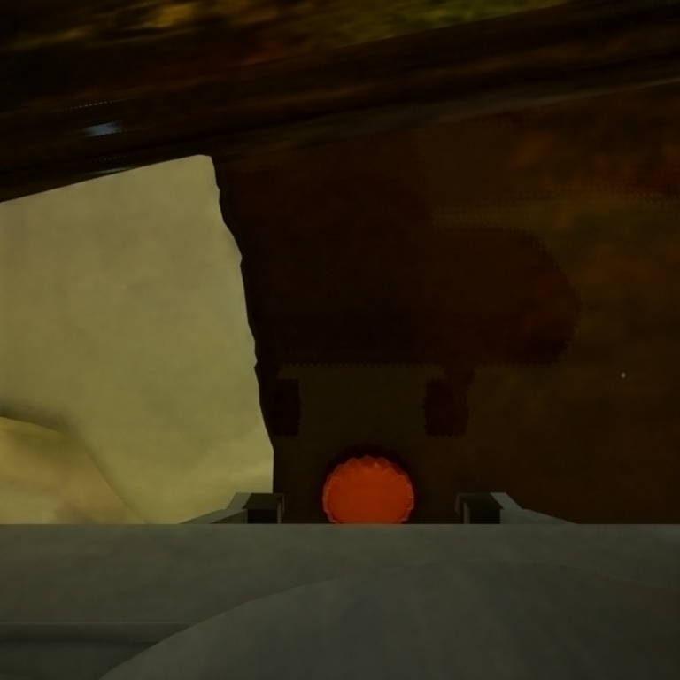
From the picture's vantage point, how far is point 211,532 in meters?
0.099

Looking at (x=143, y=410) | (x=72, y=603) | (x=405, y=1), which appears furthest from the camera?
(x=143, y=410)

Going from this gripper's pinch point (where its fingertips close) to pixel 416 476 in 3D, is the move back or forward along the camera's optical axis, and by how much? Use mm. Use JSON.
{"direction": "forward", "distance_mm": 23}

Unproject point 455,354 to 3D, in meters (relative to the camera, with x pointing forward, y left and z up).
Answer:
(0.161, -0.037, -0.005)

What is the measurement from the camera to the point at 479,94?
0.134 metres

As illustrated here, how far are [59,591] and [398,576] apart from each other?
0.233 ft

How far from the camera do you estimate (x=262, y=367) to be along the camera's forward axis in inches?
6.42

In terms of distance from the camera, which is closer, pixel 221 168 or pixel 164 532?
pixel 164 532

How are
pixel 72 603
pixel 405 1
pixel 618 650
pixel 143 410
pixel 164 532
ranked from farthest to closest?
pixel 143 410
pixel 405 1
pixel 164 532
pixel 72 603
pixel 618 650

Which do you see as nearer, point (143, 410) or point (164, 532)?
point (164, 532)

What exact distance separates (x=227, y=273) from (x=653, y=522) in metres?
0.178

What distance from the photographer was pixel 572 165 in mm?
138

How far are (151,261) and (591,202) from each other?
4.96 inches

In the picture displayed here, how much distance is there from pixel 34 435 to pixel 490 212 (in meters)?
0.161

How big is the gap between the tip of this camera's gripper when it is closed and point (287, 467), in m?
0.036

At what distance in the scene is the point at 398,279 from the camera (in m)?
0.151

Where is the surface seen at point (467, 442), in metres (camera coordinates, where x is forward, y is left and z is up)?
(0.174, -0.044, -0.035)

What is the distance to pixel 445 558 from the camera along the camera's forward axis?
8.9 cm

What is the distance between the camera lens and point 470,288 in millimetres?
152

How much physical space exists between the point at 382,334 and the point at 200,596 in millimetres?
97

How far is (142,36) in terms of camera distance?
5.50 inches

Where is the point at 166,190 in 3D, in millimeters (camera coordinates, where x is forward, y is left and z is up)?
(136, 47, 40)

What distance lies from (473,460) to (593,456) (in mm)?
42

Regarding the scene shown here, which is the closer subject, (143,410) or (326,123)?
(326,123)

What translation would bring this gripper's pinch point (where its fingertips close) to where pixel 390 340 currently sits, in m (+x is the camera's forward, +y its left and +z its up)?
(0.002, -0.007, 0.055)

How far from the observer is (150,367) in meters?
0.161

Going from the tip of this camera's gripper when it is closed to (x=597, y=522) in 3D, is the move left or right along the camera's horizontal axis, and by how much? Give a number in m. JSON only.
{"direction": "right", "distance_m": 0.087}
